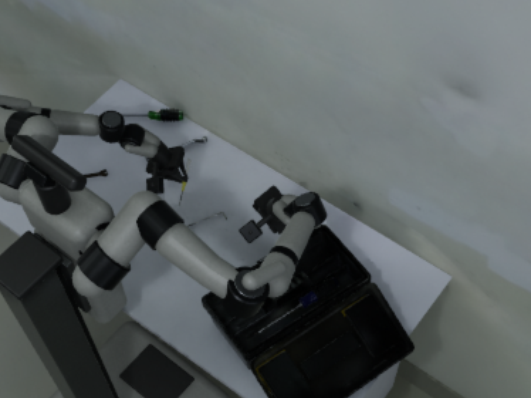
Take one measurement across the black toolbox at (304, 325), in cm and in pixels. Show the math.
Physical size ≈ 38.4 cm
Opposite edges: (247, 366), (370, 280)
Apparent size = √((370 − 247)² + (366 − 280)²) = 150 px
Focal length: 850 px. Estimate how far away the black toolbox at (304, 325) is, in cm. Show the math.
Depth = focal length × physical size / apparent size = 850 × 38.4 / 150 = 217.6 cm
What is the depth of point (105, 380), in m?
2.32
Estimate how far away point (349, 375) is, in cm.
213.3
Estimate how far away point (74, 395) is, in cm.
222.4
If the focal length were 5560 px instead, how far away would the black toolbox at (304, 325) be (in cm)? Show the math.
Depth = focal length × physical size / apparent size = 5560 × 38.4 / 150 = 1423.4 cm
